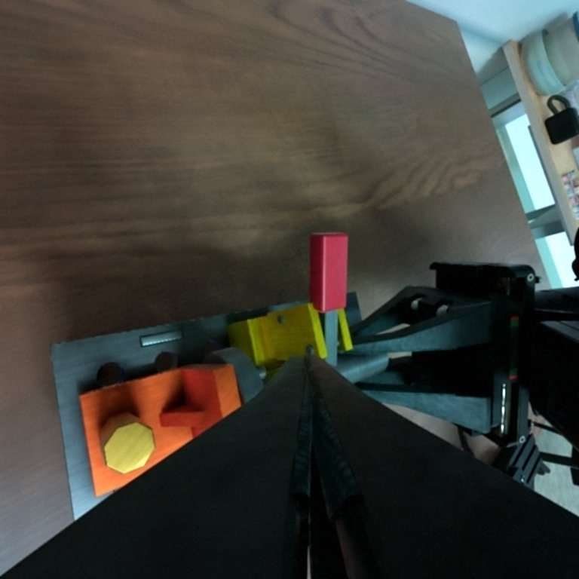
farther item, the yellow peg near (132, 436) vs the spot at pixel (326, 136): The spot at pixel (326, 136)
the spot at pixel (21, 174) distance from viewpoint: 0.211 m
viewer distance to the spot at pixel (39, 412): 0.194 m
depth reading for the spot at pixel (280, 128): 0.348 m
Distance (the yellow peg near (132, 436), the spot at pixel (39, 412)): 0.127 m
Euclidean the spot at pixel (62, 157)–the spot at pixel (459, 434): 0.364 m
spatial distance the spot at pixel (21, 174) to the spot at pixel (423, 281): 0.436 m
